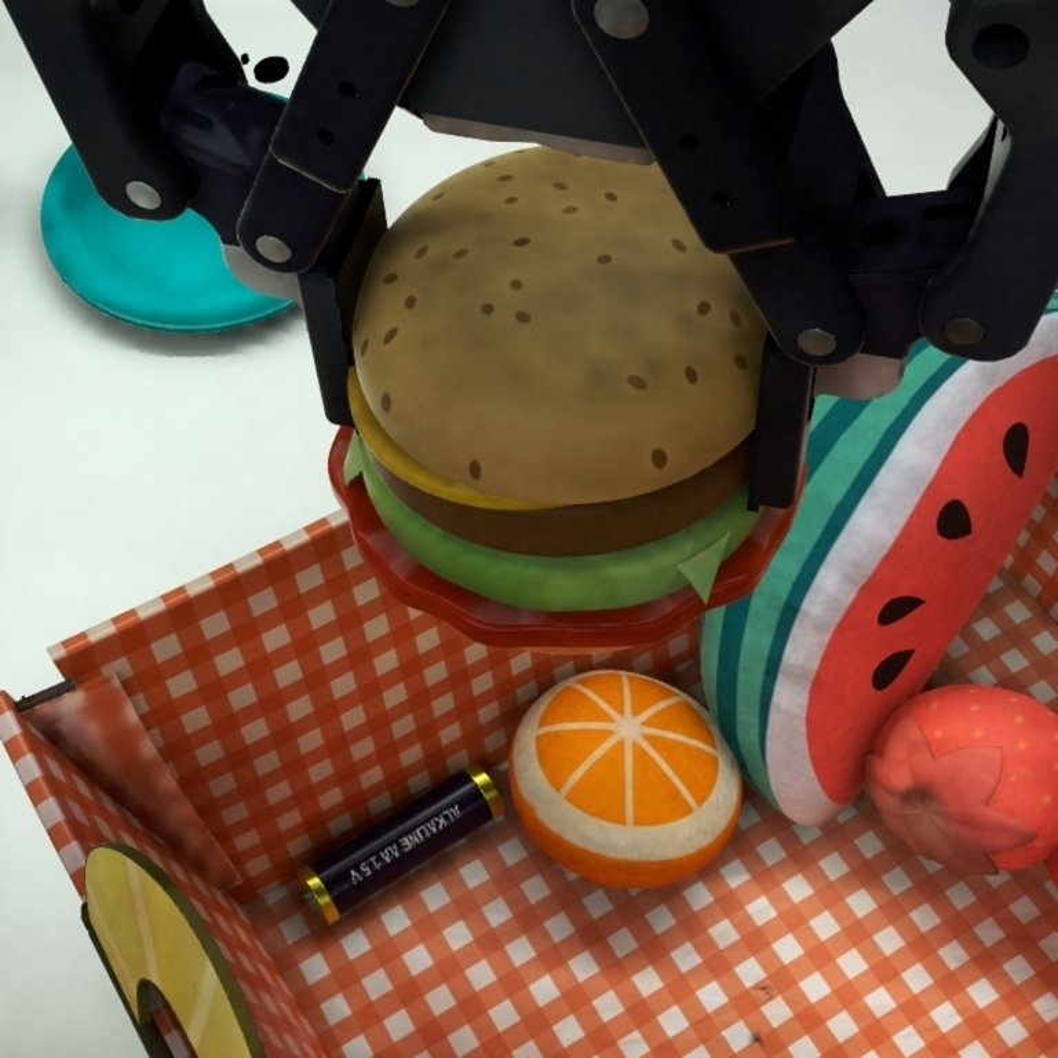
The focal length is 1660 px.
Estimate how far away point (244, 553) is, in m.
0.46
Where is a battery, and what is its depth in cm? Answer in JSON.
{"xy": [458, 799], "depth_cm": 39.1}
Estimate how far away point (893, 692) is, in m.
0.38
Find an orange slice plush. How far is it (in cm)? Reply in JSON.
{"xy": [644, 769], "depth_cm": 36.6}
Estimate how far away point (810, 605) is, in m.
0.36
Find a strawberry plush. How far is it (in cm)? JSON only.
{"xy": [925, 787], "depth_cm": 36.3}
